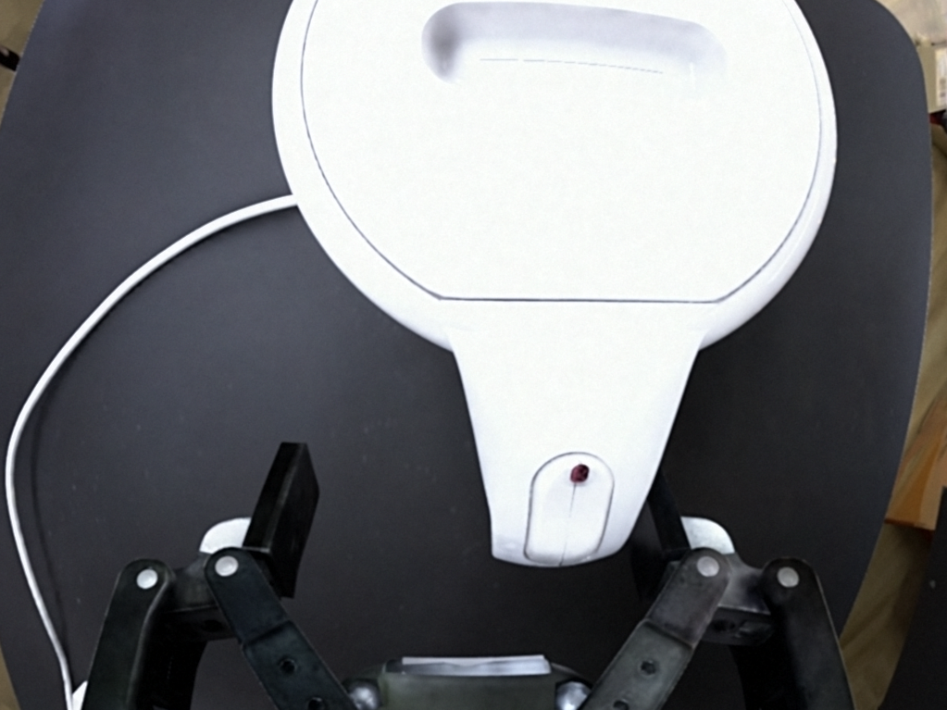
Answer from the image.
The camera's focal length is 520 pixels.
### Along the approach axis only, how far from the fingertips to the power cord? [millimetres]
97 mm

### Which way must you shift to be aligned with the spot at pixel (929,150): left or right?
right

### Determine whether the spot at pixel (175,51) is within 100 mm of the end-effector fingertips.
no

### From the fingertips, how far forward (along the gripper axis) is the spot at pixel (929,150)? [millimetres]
178 mm

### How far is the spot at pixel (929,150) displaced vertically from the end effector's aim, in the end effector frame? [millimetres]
85 mm up

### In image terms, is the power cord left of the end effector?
yes

